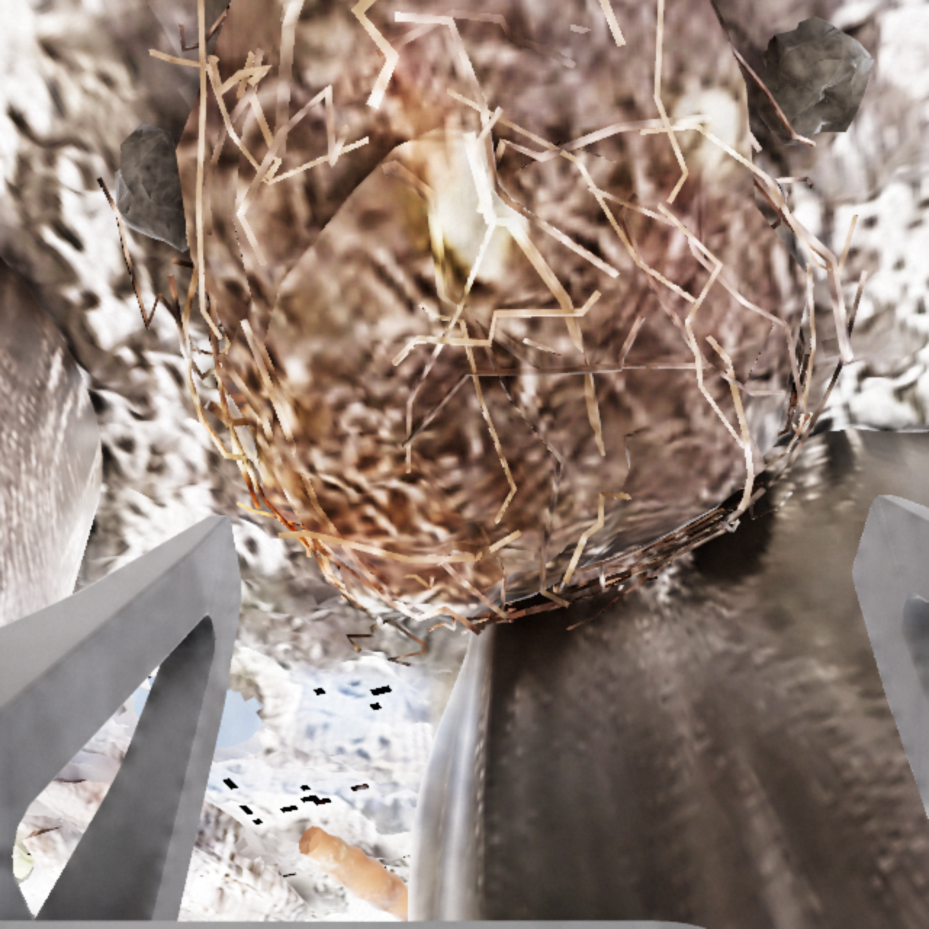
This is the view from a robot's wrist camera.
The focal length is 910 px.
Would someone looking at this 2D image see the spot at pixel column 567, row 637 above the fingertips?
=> Nope.
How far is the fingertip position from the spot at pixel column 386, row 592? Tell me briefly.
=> About 2.8 inches.
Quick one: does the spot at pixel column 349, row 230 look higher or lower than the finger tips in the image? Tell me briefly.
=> In the image, the spot at pixel column 349, row 230 appears higher than the finger tips.
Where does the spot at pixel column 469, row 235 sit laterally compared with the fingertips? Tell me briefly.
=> 0.4 inches to the left.
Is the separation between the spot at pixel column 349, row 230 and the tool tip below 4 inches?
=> Yep
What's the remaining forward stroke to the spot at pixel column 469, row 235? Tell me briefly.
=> 1.6 inches ahead.
